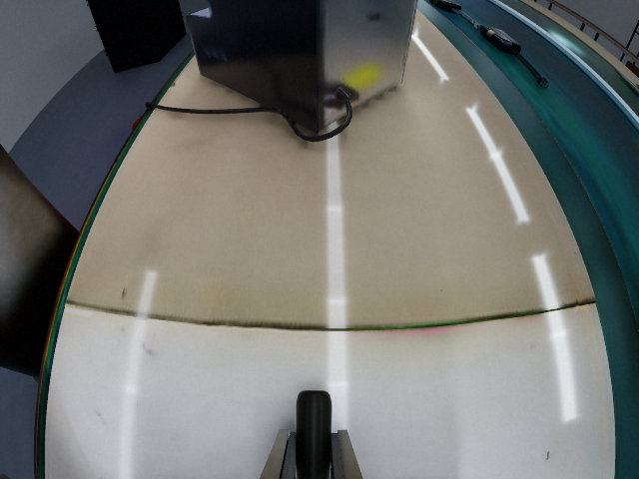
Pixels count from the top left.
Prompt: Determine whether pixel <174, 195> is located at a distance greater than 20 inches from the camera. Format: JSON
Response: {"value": false}

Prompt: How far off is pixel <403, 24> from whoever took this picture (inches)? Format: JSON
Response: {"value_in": 7.9}

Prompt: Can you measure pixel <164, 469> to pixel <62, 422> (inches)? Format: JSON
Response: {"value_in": 3.1}

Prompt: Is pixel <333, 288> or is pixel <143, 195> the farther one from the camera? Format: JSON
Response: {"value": "pixel <143, 195>"}

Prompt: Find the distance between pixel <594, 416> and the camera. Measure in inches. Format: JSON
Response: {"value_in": 4.2}

